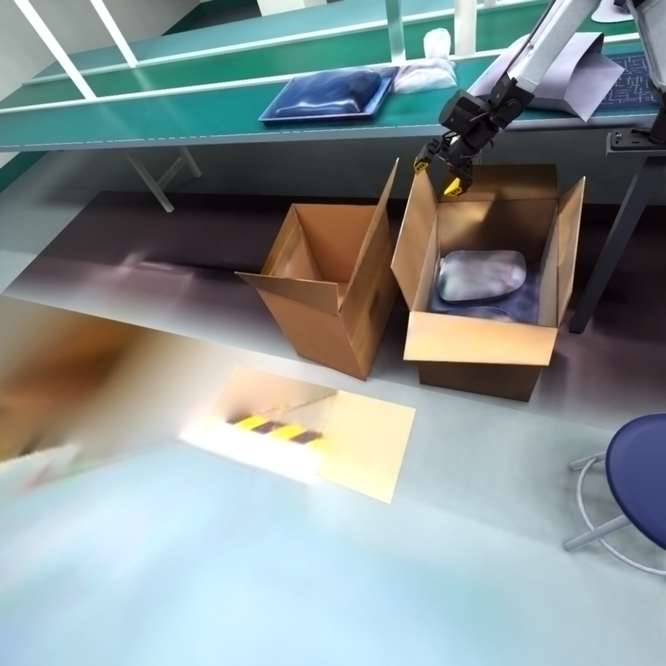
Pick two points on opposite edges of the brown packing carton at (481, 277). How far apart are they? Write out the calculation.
True size: about 77.7 cm
Edge pixels: (462, 391), (500, 164)
Size in pixels = sqrt((500 - 462)^2 + (391 - 164)^2) = 230 px
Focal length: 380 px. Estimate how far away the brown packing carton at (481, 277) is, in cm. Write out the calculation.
Distance from the camera = focal length * true size / size in pixels = 380 * 77.7 / 230 = 128.4 cm
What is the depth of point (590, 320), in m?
1.47
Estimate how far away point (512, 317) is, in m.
1.27
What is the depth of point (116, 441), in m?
1.71
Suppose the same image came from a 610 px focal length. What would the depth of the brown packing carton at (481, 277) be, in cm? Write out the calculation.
Distance from the camera = focal length * true size / size in pixels = 610 * 77.7 / 230 = 206.1 cm
